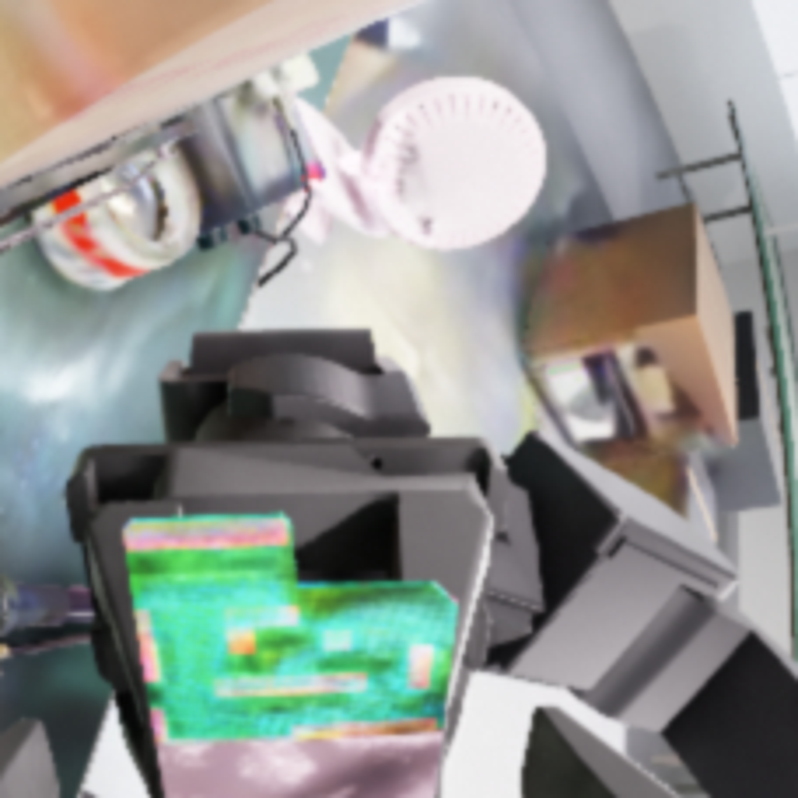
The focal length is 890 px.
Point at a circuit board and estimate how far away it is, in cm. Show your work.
Position in the image: (341, 701)
Endpoints: (154, 738), (443, 726)
Size in pixels = √((443 - 154)² + (738 - 726)²) = 289 px
Physical size ≈ 3.9 cm
Depth = focal length × physical size / size in pixels = 890 × 3.9 / 289 = 12.0 cm
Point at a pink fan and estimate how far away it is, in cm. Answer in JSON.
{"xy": [474, 166], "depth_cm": 55.6}
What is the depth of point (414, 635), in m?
0.110
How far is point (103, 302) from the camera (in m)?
0.455
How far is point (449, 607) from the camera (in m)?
0.108
